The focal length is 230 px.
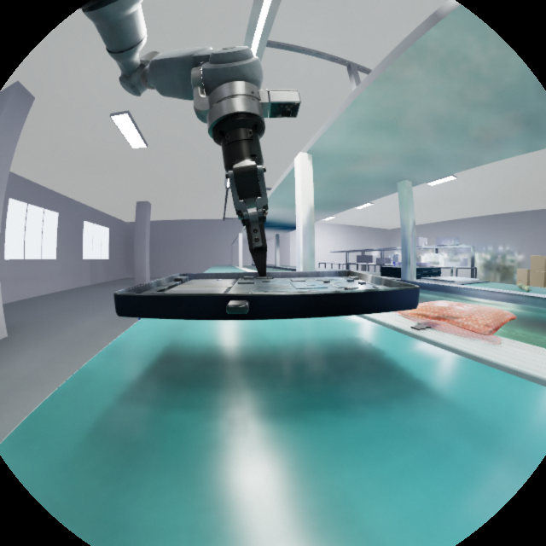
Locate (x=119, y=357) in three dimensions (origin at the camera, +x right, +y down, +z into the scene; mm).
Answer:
(-149, 82, 173)

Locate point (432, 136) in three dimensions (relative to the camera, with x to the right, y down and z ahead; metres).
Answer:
(0.479, -0.407, 0.470)

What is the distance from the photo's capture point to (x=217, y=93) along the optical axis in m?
0.217

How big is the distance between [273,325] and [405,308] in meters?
0.207

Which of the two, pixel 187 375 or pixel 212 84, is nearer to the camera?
pixel 187 375

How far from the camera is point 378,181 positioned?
3.043ft

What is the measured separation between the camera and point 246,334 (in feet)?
0.891

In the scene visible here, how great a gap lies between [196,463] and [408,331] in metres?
0.262

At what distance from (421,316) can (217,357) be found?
0.933ft

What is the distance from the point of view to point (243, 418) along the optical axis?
4.44 inches

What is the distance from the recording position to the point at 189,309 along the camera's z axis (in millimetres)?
125

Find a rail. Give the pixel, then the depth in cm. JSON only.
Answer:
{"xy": [503, 353], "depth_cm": 12.6}

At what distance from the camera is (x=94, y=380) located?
12.6 centimetres

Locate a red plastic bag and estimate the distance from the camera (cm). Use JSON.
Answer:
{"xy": [461, 321], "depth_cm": 22.0}

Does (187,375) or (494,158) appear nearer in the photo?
(187,375)

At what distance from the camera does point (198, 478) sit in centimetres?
6.5

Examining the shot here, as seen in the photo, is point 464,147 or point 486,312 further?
point 464,147

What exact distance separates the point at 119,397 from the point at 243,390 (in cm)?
9.0

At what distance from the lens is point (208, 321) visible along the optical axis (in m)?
0.331
